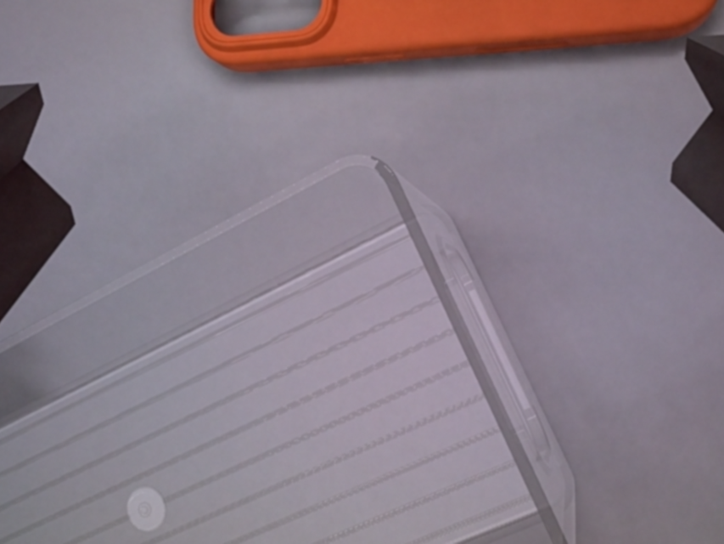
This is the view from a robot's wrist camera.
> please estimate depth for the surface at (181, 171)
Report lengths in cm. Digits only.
25.4
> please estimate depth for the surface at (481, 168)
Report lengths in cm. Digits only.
22.6
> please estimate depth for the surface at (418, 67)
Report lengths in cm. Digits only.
23.3
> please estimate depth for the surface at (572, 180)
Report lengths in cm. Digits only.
21.8
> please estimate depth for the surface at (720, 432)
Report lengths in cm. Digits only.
20.5
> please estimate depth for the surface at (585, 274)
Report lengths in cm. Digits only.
21.6
